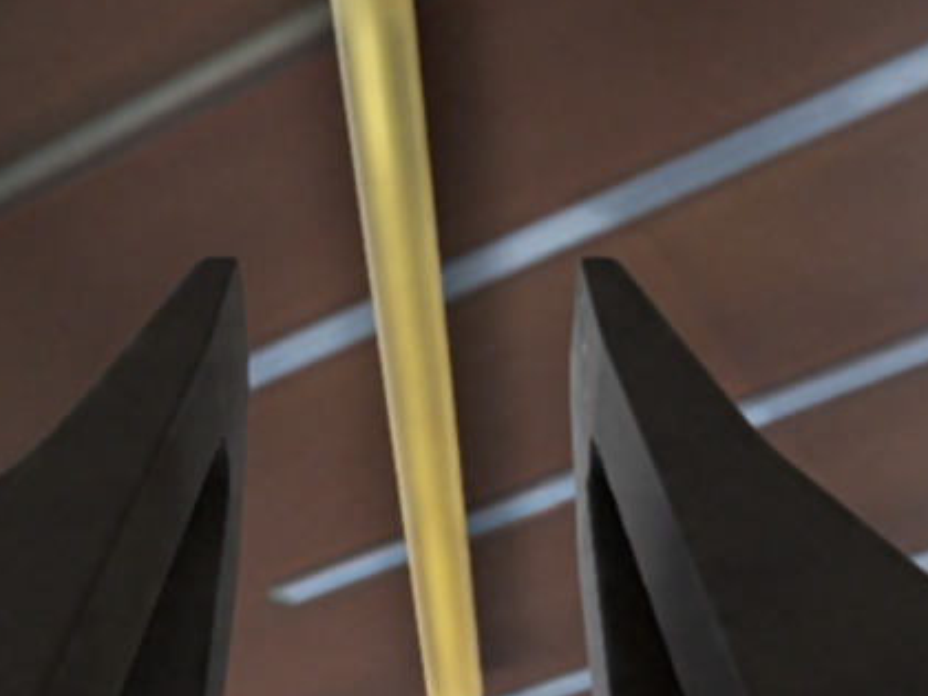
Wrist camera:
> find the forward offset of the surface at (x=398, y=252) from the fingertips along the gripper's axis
Roughly 0.016 m.
